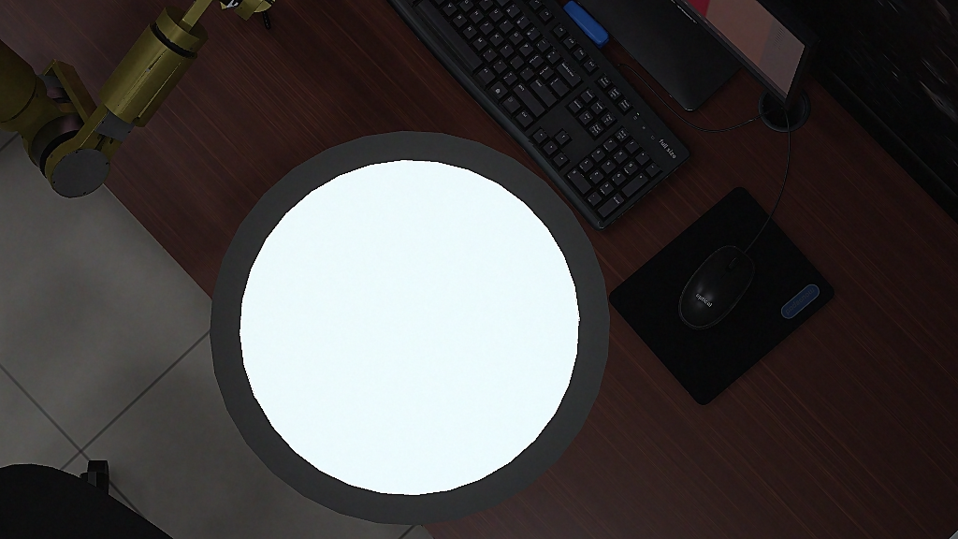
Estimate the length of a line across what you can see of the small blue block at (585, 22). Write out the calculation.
Real size ≈ 6.9 cm
Opposite edges: (566, 3), (606, 43)
Size in pixels = √((606 - 566)² + (43 - 3)²) = 57 px
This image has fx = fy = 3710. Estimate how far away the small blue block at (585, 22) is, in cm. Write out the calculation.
Distance = focal length × real size / size in pixels = 3710 × 6.9 / 57 = 449.1 cm
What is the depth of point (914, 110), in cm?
448.7
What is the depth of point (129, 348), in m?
5.23
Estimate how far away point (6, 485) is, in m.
4.71
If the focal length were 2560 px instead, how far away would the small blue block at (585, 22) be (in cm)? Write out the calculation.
Distance = focal length × real size / size in pixels = 2560 × 6.9 / 57 = 309.9 cm
